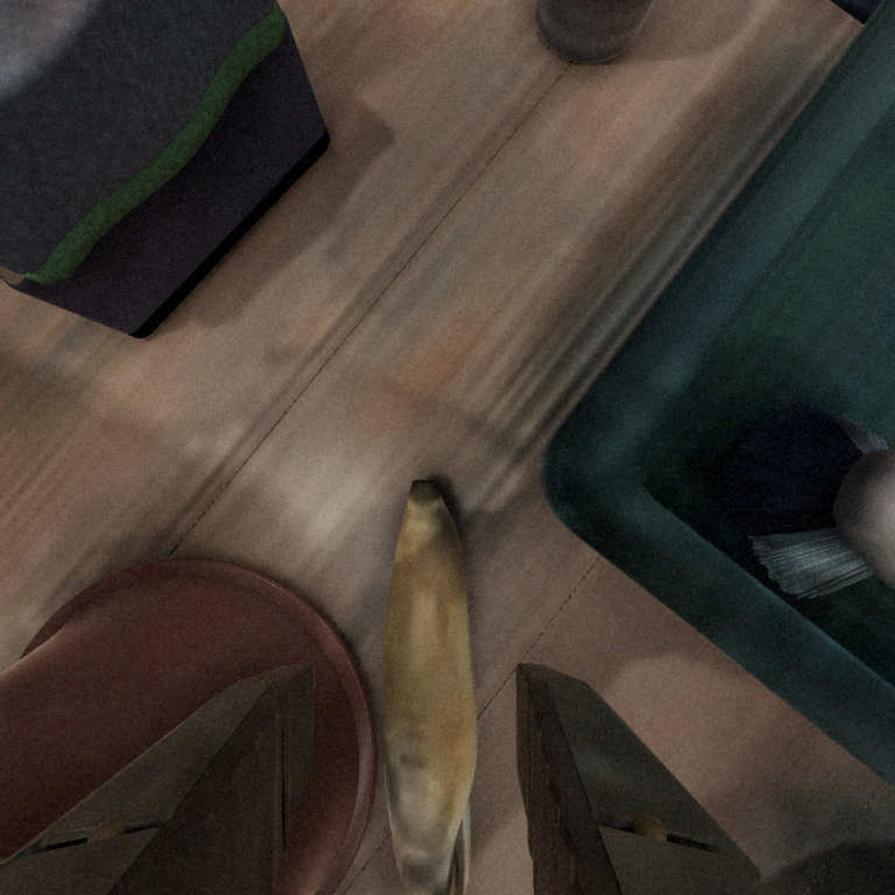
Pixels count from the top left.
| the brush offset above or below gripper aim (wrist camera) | 48 mm up. |
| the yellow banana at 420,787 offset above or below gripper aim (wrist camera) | 47 mm down. |
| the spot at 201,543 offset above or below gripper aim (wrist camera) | 23 mm up. |
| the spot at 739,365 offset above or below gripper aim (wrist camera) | 102 mm up. |
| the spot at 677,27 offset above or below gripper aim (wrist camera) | 266 mm up. |
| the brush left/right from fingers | 134 mm to the right. |
